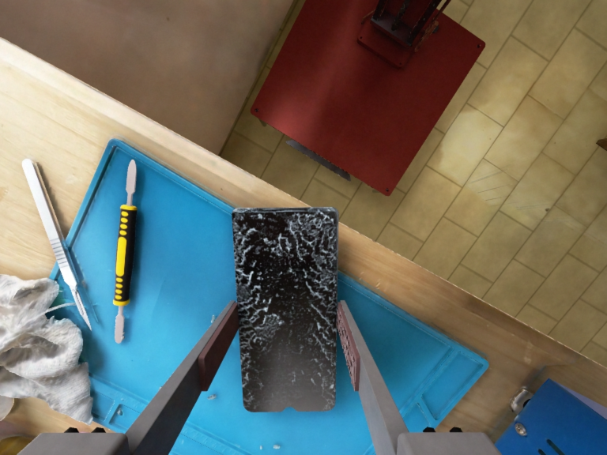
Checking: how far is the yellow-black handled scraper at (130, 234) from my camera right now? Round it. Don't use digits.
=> six inches
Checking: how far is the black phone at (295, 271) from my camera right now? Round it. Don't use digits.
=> six inches
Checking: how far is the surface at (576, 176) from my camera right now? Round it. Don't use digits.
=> thirty-eight inches
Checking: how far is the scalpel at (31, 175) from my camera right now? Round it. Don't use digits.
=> six inches
